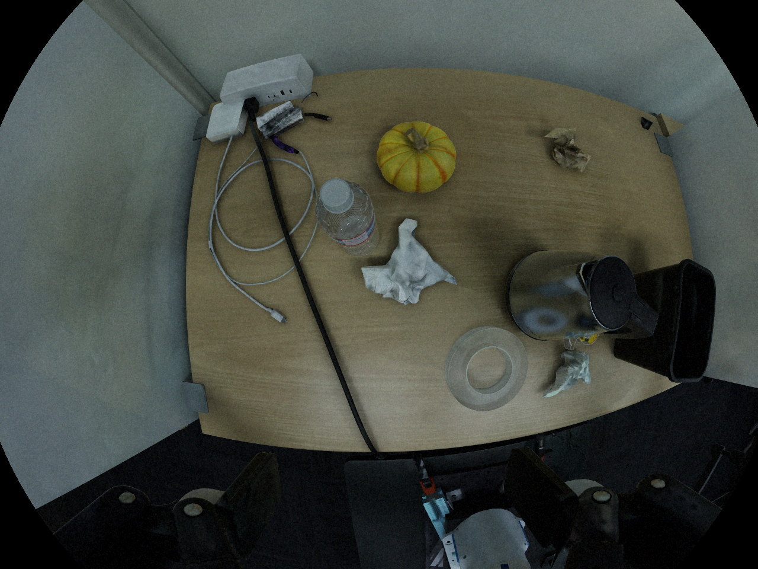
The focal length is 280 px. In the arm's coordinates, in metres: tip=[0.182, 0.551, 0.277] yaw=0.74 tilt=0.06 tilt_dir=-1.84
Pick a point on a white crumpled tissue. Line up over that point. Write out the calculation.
White crumpled tissue: at (413, 261)
Where the gripper would land: (393, 343)
Offset right in the picture ≈ 0.028 m
Offset up in the picture ≈ 0.119 m
Picture right, in the arm's axes = (cos(yaw), sin(yaw)) = (cos(0.74), sin(0.74)) = (0.738, 0.674)
Picture up, in the arm's axes = (-sin(yaw), cos(yaw)) = (-0.674, 0.738)
Move = offset right * picture right + offset up * picture up = 0.028 * (0.738, 0.674) + 0.119 * (-0.674, 0.738) = (-0.060, 0.107) m
Goal = tip + move = (0.182, 0.551) + (-0.060, 0.107) = (0.122, 0.658) m
Distance to move = sqrt((-0.060)^2 + 0.107^2) = 0.123 m
Lined up already (within 0.02 m)? 0.123 >= 0.02, so no
